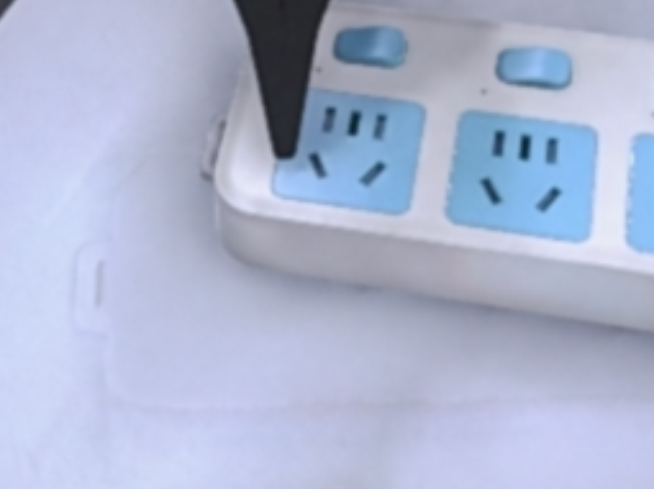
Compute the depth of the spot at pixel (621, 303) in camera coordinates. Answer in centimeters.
I'd estimate 26.7 cm.

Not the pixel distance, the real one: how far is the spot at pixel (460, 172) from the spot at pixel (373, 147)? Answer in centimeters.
Close to 2.2 cm.

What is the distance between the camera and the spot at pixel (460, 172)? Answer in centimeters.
It's 26.7 cm away.

